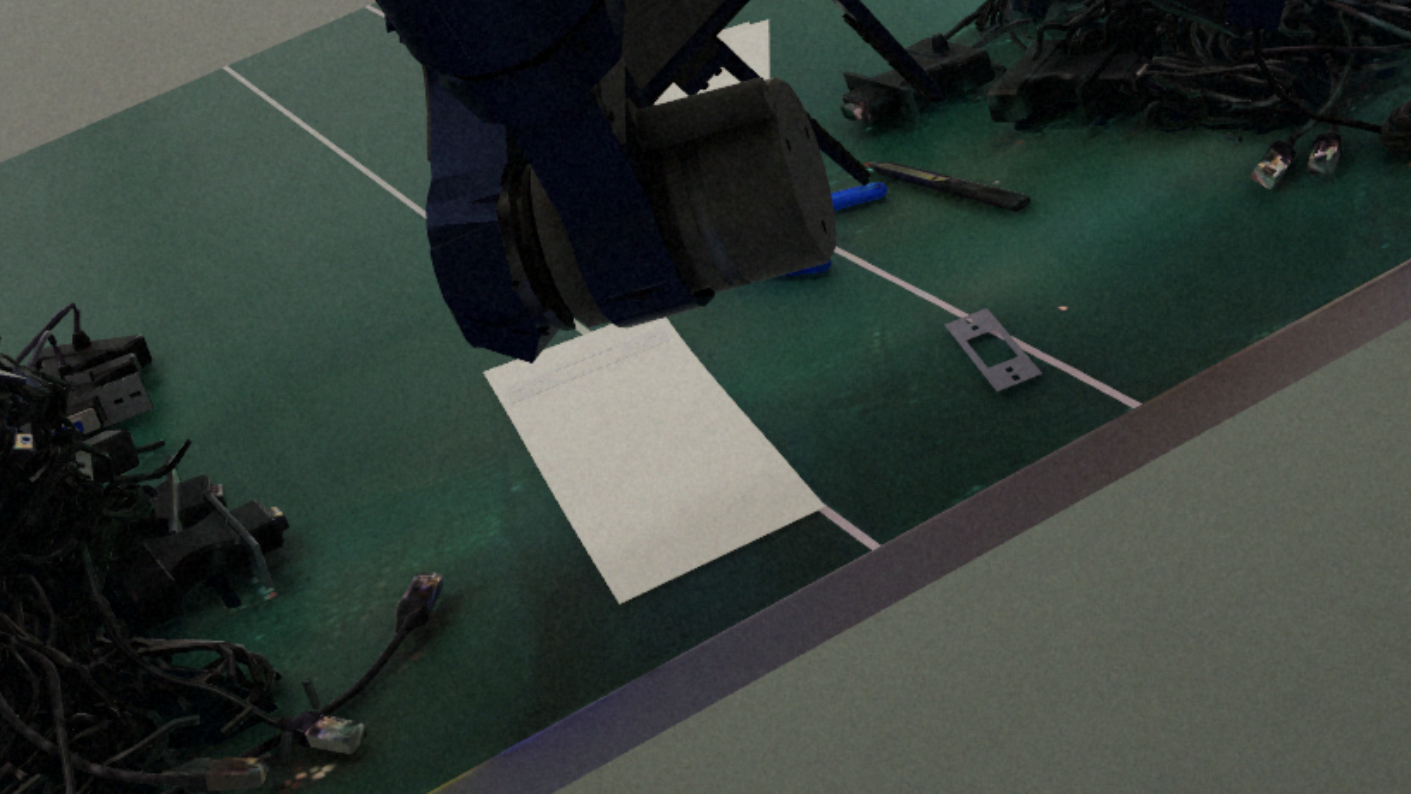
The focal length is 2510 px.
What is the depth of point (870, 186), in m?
1.339
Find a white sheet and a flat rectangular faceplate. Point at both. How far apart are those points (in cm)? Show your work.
White sheet: at (645, 446), depth: about 114.5 cm
Flat rectangular faceplate: at (957, 328), depth: about 115.8 cm
Offset in the image plane: about 15.3 cm
Depth offset = 115.8 - 114.5 = 1.3 cm
Total distance = sqrt(offset in the image plane^2 + depth offset^2) = sqrt(15.3^2 + 1.3^2) = 15.4 cm
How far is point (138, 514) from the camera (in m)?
1.102
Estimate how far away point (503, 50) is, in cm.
71.9
